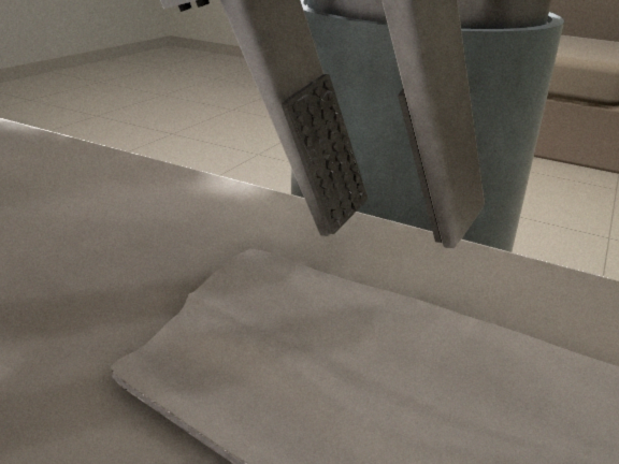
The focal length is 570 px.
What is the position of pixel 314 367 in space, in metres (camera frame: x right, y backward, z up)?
(0.001, -0.160, -0.038)

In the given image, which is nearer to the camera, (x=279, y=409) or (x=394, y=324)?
(x=279, y=409)

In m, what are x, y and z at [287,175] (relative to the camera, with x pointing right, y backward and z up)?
(-0.083, -2.170, 0.215)

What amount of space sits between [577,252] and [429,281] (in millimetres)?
1689

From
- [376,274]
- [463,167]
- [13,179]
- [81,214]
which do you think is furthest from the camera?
[13,179]

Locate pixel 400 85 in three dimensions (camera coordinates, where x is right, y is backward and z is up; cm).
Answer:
(5.1, -31.6, 8.2)

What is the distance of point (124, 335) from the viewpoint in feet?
0.592

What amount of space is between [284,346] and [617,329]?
0.372 ft

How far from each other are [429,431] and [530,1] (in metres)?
0.267

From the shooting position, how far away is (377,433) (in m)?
0.140

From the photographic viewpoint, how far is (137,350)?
0.553ft

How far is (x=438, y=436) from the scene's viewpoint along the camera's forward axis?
0.140m

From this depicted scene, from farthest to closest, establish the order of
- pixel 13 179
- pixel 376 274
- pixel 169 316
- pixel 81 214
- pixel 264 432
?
pixel 13 179, pixel 81 214, pixel 376 274, pixel 169 316, pixel 264 432

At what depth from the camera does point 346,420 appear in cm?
14.4

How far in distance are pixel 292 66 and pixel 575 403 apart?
0.424 ft

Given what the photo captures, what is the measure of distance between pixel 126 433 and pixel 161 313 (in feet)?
0.165

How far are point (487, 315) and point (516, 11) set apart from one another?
20.0 centimetres

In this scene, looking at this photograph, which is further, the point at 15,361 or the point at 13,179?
the point at 13,179

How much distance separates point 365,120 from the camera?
0.333m

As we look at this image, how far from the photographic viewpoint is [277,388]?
0.155 m

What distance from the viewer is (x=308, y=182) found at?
7.50 inches

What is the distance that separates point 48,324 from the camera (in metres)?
0.184

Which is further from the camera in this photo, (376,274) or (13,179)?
(13,179)
